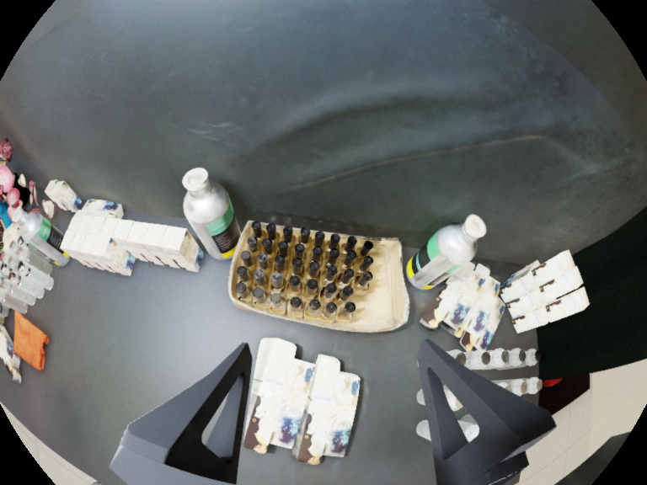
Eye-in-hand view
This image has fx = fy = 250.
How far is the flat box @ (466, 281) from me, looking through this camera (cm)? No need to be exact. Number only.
42
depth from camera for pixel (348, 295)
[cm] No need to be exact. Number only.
35
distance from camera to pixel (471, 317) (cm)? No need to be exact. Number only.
40
